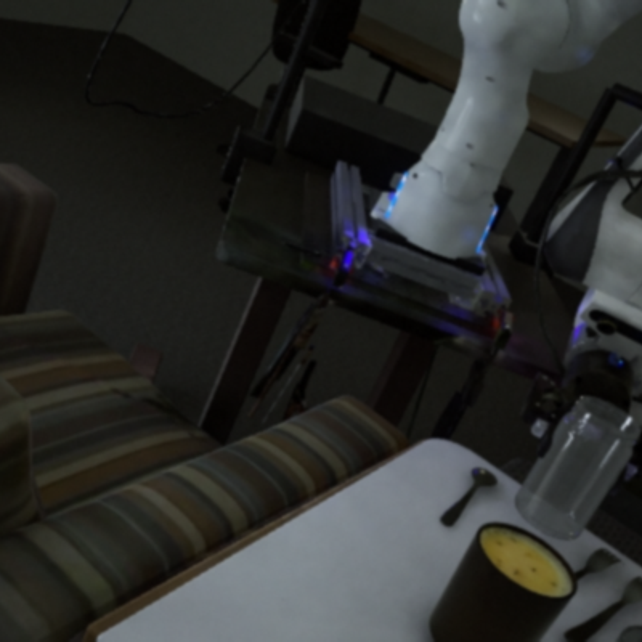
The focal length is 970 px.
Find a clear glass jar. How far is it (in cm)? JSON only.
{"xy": [581, 480], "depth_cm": 96.3}
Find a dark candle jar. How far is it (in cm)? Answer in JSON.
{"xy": [504, 591], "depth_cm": 76.2}
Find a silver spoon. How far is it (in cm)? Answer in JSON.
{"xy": [479, 475], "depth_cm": 108.4}
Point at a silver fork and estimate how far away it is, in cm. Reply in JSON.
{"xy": [631, 591], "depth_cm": 98.0}
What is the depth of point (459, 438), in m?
2.729
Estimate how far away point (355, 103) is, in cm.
206.0
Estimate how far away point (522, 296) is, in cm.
159.8
